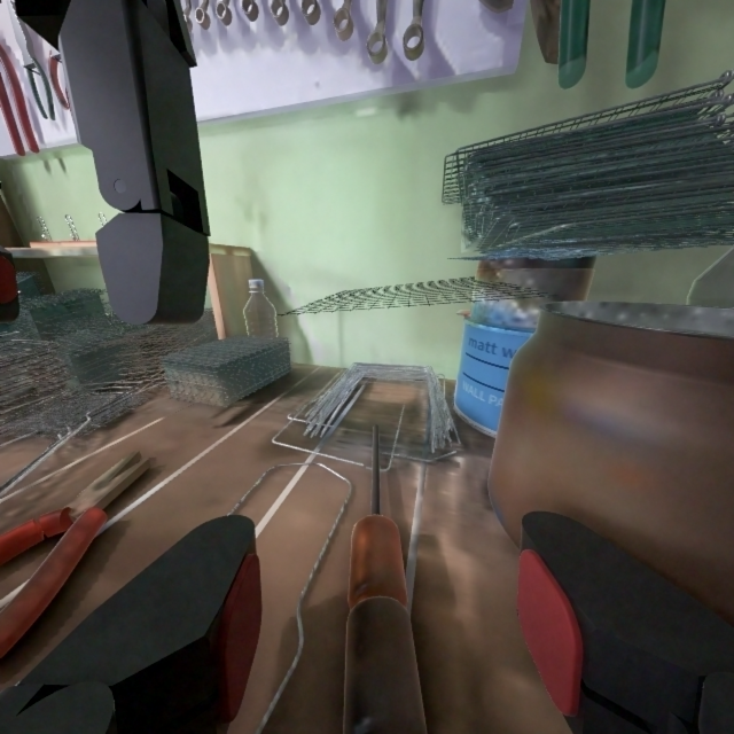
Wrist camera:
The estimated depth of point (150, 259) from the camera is 13.1 cm.
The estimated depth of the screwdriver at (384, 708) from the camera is 8.0 cm.
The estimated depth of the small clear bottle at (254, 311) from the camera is 39.8 cm.
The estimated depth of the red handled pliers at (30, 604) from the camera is 11.8 cm.
